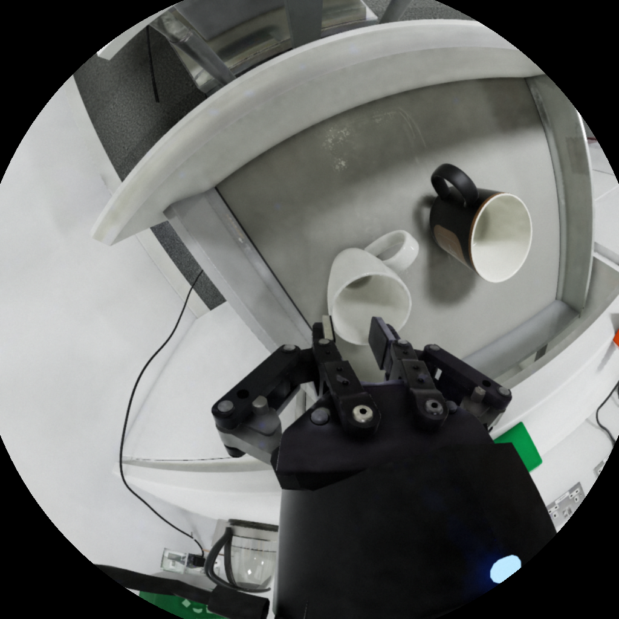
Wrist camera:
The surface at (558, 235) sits 217 mm from the camera.
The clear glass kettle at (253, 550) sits 344 mm from the camera.
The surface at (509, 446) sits 32 mm from the camera.
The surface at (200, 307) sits 1052 mm from the camera.
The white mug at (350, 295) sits 261 mm from the camera.
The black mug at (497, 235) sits 201 mm from the camera.
